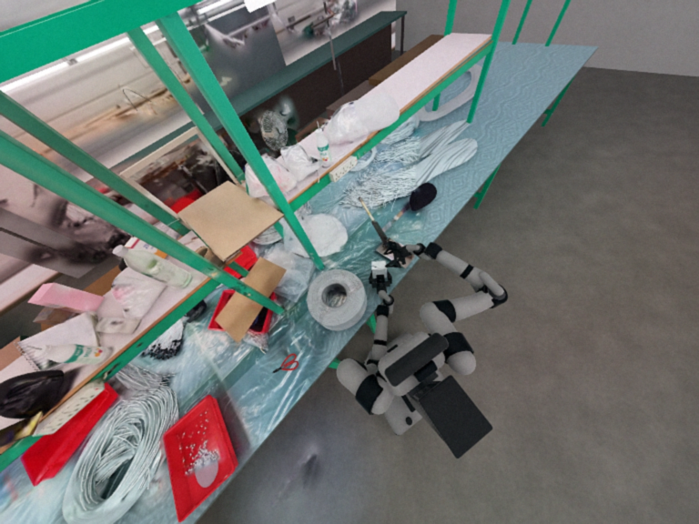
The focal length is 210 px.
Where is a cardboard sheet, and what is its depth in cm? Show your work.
Pixel: (222, 231)
Endpoints: (200, 238), (254, 197)
Size in the image = sqrt((254 - 200)**2 + (238 - 197)**2) = 68 px
Physical size ~ 27.1 cm
Distance = focal length * physical size / size in the image = 210 * 27.1 / 68 = 83.7 cm
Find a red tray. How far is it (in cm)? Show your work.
Pixel: (178, 451)
Endpoints: (167, 463), (233, 451)
Size in the image = sqrt((233 - 167)**2 + (463 - 451)**2) = 67 px
Physical size ~ 28.9 cm
Distance = focal length * physical size / size in the image = 210 * 28.9 / 67 = 90.6 cm
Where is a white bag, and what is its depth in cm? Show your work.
Pixel: (293, 156)
Endpoints: (291, 145), (311, 172)
Size in the image = sqrt((311 - 291)**2 + (172 - 145)**2) = 34 px
Physical size ~ 15.4 cm
Distance = focal length * physical size / size in the image = 210 * 15.4 / 34 = 95.1 cm
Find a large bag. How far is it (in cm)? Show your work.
Pixel: (348, 129)
Endpoints: (326, 129), (397, 104)
Size in the image = sqrt((397 - 326)**2 + (129 - 104)**2) = 75 px
Physical size ~ 37.0 cm
Distance = focal length * physical size / size in the image = 210 * 37.0 / 75 = 103.6 cm
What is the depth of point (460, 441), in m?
0.46
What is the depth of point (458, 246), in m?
2.06
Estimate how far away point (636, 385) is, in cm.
135.1
